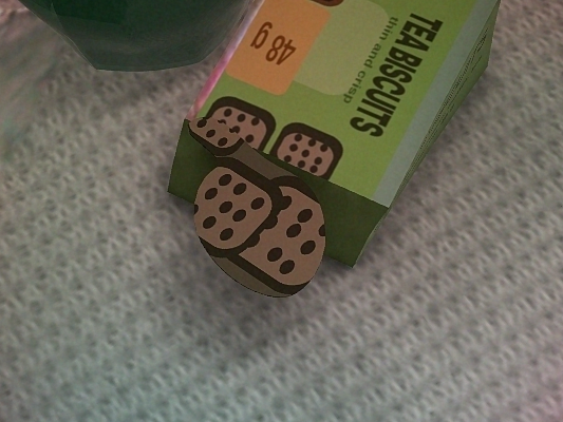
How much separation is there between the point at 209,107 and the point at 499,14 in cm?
14.1

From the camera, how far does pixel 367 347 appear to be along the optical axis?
0.49 metres

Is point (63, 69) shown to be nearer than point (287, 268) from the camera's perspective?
No

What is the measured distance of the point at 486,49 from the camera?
54.3cm

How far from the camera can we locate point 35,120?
21.58 inches

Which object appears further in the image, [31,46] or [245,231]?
[31,46]

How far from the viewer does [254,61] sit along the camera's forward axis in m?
0.51

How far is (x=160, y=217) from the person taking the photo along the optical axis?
52.4cm

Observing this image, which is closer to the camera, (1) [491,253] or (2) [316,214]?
(2) [316,214]

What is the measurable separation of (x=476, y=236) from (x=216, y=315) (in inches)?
3.75

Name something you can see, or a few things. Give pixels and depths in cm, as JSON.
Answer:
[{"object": "cookie box", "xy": [278, 202], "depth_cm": 47.4}]

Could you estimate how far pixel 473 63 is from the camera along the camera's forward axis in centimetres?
53.4

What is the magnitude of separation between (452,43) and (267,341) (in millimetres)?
118

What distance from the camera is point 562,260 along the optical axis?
51.4 cm

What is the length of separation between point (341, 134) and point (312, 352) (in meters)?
0.07

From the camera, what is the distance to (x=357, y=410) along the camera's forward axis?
1.583ft

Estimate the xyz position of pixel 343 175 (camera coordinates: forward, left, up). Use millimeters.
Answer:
(480, -20, 11)

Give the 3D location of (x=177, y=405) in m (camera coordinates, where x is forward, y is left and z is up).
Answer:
(0.484, 0.033, -0.063)
